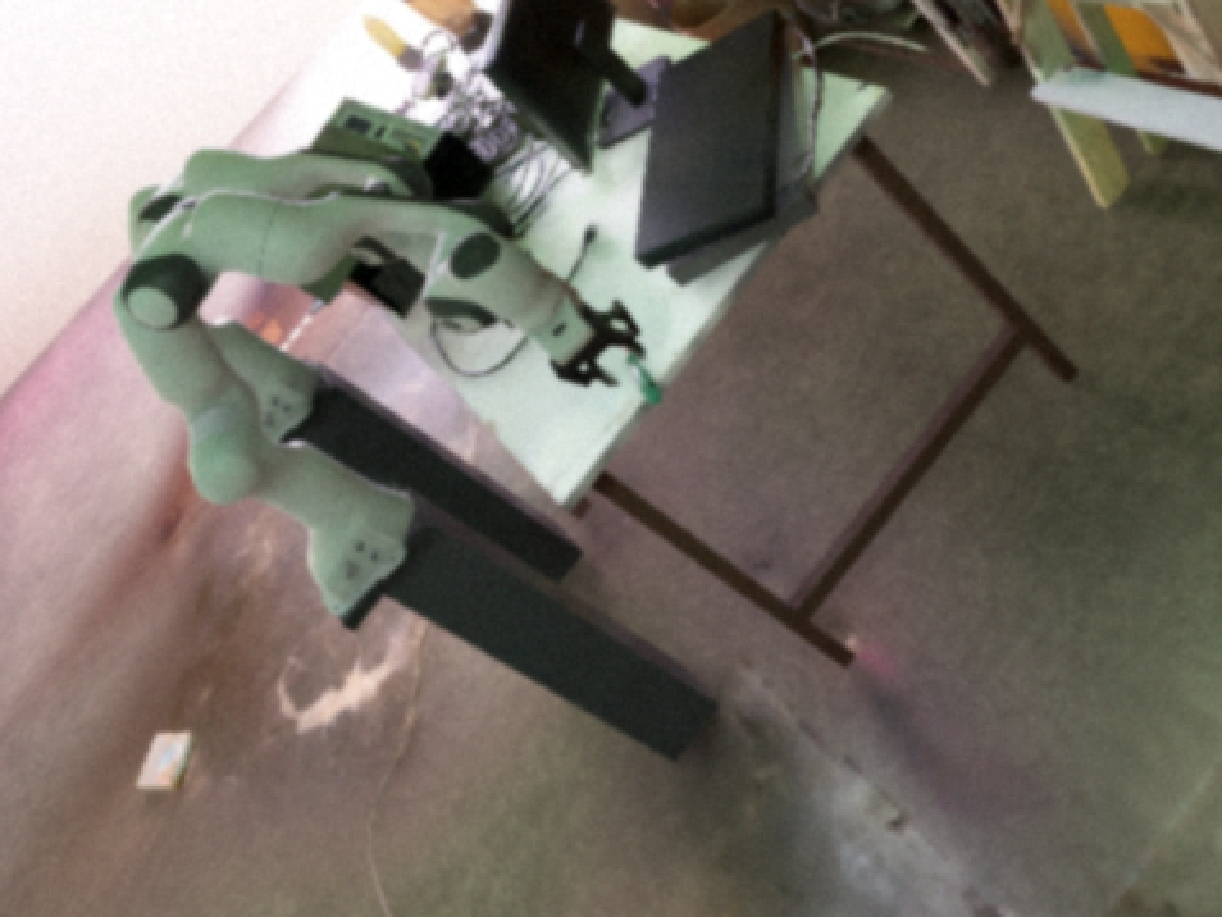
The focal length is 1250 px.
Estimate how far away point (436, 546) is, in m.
2.049
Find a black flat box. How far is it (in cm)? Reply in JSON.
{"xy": [700, 206], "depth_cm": 183.6}
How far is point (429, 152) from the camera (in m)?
2.451
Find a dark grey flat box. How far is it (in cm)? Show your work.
Pixel: (695, 262)
Edges: (676, 284), (817, 186)
Size in the image = sqrt((817 - 676)^2 + (284 - 186)^2) = 172 px
Real size: about 25.4 cm
Depth = focal length * real size / size in the image = 1250 * 25.4 / 172 = 184.6 cm
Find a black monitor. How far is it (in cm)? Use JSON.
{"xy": [546, 34], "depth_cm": 215.3}
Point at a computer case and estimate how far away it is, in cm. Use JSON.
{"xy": [462, 165], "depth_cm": 246.1}
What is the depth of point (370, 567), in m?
2.022
